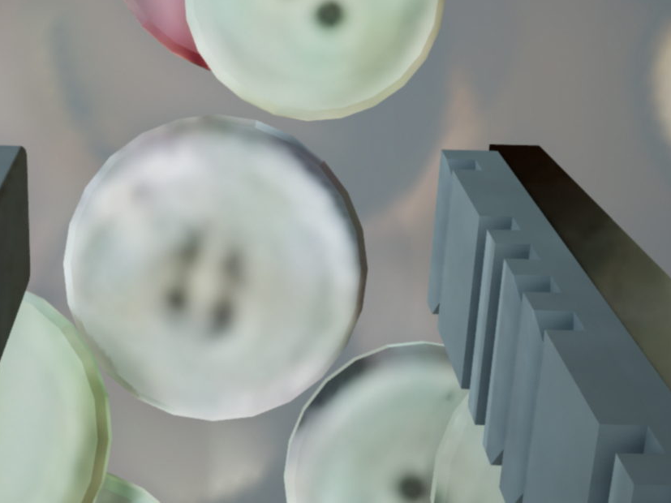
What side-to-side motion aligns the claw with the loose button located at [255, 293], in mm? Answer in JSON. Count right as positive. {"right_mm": 2}
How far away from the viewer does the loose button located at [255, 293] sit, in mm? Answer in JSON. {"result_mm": 93}
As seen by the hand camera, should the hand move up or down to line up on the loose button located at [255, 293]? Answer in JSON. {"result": "down"}
